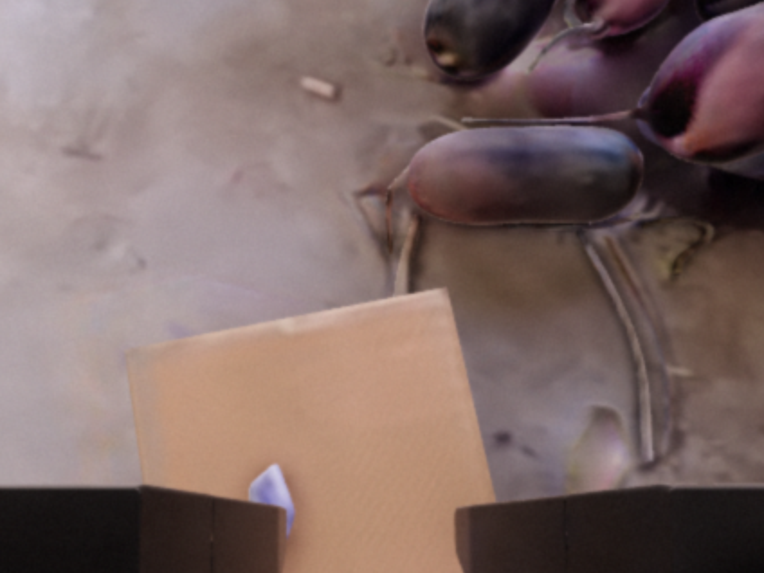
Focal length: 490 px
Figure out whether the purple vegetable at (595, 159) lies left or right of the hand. right
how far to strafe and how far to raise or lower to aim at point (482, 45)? right 8.8 cm, then up 24.7 cm
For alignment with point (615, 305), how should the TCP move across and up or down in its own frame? right 18.0 cm, then up 7.0 cm
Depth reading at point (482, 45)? 33.2 cm
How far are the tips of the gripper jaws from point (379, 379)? 7.0 cm
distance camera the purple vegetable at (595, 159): 29.8 cm
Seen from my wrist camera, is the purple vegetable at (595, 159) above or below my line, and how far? up 15.7 cm
